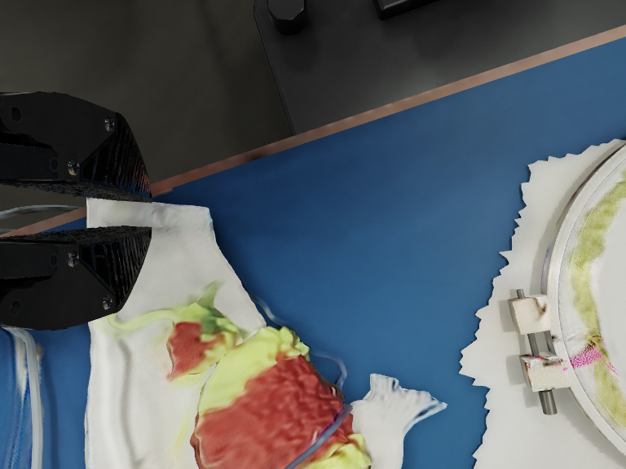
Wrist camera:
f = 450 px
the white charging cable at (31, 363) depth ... 19.0 cm
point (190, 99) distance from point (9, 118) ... 91.0 cm
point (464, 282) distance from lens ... 19.6 cm
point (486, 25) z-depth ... 62.0 cm
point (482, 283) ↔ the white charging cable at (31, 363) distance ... 19.8 cm
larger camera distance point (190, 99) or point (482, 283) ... point (190, 99)
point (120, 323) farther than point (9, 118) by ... 10.3 cm
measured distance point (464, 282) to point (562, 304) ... 3.7 cm
